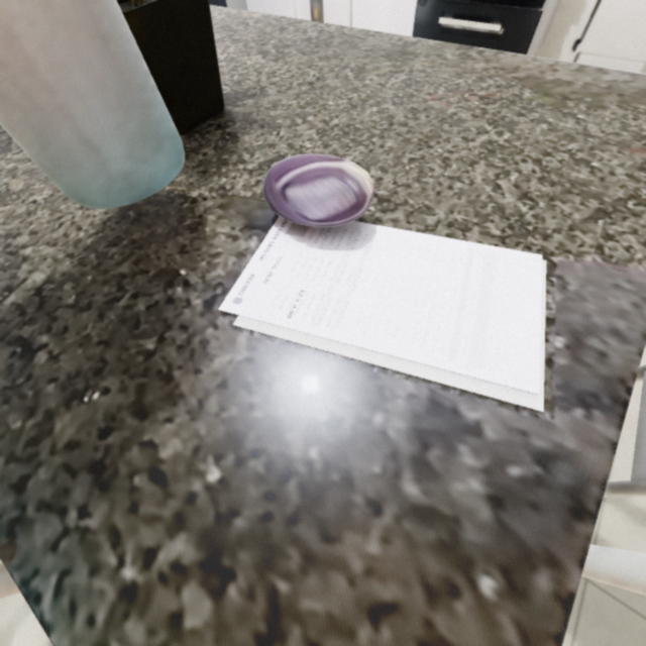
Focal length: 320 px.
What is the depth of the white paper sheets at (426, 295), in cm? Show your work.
Actual size ≈ 21.9 cm
Edges: (257, 250), (540, 325)
Size in the image = sqrt((540 - 257)^2 + (325 - 250)^2) = 293 px
Depth = focal length * actual size / size in the image = 320 * 21.9 / 293 = 23.9 cm
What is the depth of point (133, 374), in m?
0.219
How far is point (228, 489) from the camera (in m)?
0.178
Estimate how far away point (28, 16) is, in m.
0.157
